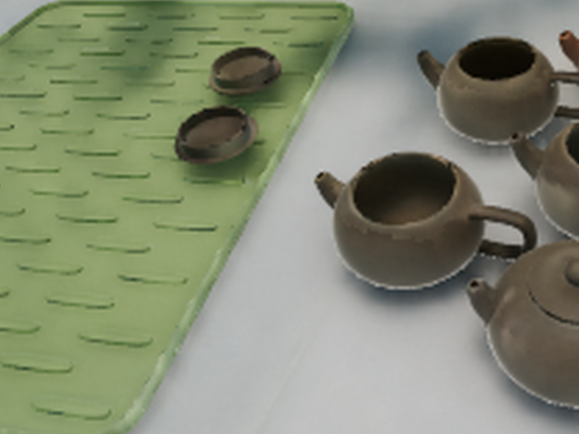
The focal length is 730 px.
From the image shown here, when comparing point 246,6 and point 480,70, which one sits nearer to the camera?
point 480,70

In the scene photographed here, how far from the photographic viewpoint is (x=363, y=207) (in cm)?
41.0

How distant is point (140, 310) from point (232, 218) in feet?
0.242

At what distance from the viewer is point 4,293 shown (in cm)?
43.6

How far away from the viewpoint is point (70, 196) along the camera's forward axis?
0.490 metres

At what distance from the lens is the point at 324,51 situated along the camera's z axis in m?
0.557

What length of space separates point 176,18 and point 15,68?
13.2cm

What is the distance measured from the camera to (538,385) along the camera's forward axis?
291 millimetres

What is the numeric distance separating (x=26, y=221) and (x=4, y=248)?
23 mm

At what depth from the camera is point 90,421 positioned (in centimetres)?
36.1

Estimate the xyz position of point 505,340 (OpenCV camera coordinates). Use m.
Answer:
(0.092, 0.053, 0.302)

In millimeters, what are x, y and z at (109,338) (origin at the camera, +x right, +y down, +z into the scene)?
(-86, 60, 393)

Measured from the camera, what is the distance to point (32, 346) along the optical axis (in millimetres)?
405

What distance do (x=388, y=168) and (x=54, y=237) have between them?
203 millimetres

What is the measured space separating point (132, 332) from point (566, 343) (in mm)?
217

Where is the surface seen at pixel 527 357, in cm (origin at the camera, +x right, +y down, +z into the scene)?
(9.8, 5.8, 29.2)

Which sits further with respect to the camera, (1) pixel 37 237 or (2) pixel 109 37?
(2) pixel 109 37

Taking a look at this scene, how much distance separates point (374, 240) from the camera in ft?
1.148

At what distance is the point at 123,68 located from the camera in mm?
595

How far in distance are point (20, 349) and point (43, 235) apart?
0.271 ft

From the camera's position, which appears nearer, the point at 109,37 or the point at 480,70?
the point at 480,70
